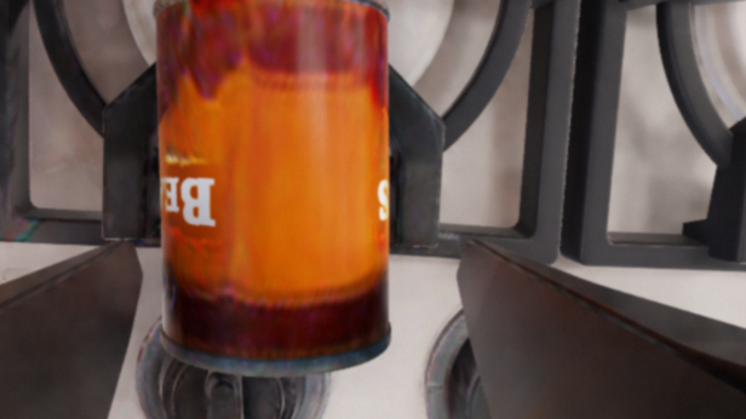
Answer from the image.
(1) Can you tell me the distance from the gripper's fingers to the point at (711, 299)? In metres, please. Digits only.
Solution: 0.118
(2) Can you tell me the distance from the gripper's fingers to the point at (53, 13)? In metres, please. Digits only.
Solution: 0.079
